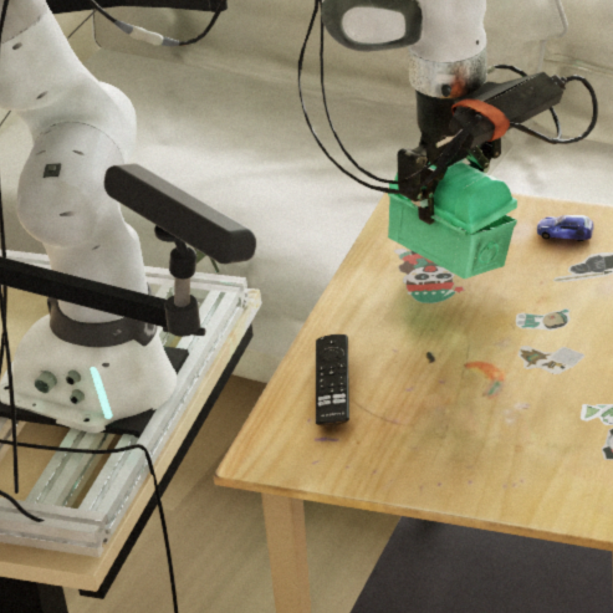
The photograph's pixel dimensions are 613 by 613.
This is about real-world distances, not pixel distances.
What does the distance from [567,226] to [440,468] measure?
0.449m

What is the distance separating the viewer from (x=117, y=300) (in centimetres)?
206.0

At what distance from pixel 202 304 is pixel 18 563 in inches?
20.33

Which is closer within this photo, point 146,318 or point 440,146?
point 146,318

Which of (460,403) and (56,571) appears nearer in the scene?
(460,403)

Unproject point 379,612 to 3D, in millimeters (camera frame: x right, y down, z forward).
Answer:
(96, 402, 2974)

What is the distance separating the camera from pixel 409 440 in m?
2.447

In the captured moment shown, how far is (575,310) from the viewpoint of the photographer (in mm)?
2614

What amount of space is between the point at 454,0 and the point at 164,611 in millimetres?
1512

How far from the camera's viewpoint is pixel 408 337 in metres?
2.600

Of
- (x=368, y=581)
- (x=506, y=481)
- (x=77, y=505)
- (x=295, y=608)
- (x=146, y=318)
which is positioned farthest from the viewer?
(x=368, y=581)

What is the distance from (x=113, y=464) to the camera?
8.991 feet

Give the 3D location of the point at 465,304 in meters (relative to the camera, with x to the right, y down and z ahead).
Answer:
(0.186, -0.003, 2.643)

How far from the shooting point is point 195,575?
3.722 meters

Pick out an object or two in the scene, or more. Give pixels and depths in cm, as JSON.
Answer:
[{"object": "black remote control", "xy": [326, 413], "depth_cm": 247.6}]

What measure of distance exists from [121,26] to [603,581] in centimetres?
102.8

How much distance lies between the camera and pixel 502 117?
2484 mm

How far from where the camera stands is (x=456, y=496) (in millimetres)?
2364
